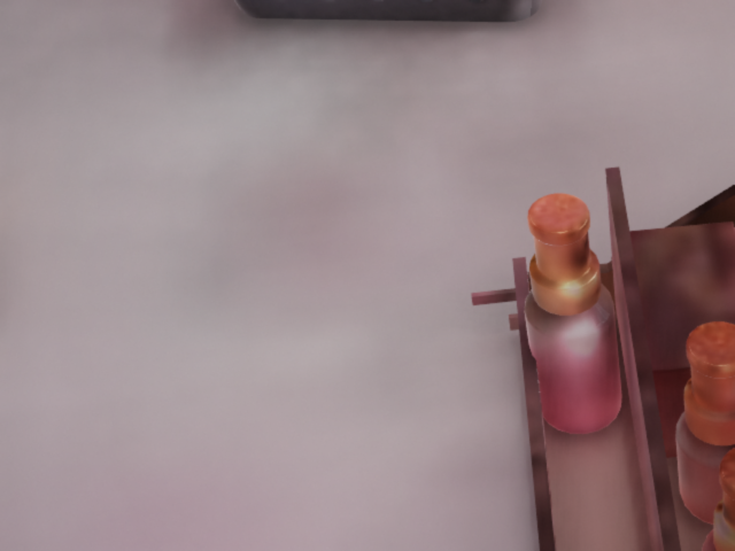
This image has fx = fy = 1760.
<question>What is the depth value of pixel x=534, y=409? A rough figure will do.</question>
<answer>Approx. 37 cm.</answer>
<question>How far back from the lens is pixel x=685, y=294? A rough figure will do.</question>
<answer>Approx. 38 cm.</answer>
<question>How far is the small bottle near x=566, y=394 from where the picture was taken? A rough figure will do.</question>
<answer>Approx. 38 cm.</answer>
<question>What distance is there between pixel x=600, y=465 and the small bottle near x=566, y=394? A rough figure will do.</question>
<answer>Approx. 2 cm.</answer>
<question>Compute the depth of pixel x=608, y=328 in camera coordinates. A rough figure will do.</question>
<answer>Approx. 37 cm.</answer>
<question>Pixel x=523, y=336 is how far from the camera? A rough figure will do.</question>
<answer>Approx. 39 cm.</answer>
